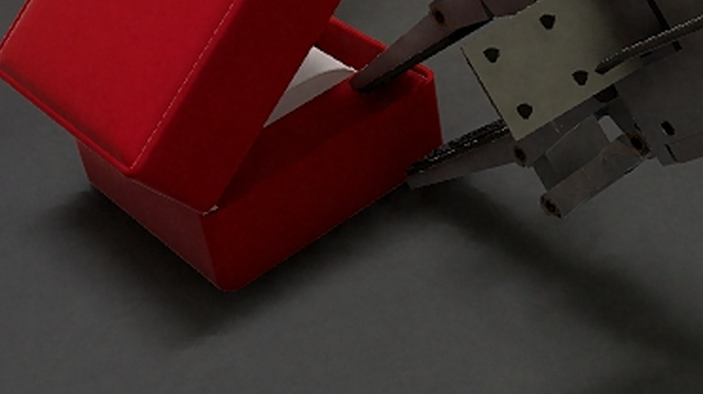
the spot at pixel (601, 285) depth (from camera): 46.1 cm
the spot at pixel (59, 93) z distance from camera: 46.1 cm
the spot at pixel (607, 326) depth: 44.6 cm
the spot at pixel (518, 349) distance from lens: 44.4 cm
camera-to-spot at pixel (251, 338) distance: 46.6 cm
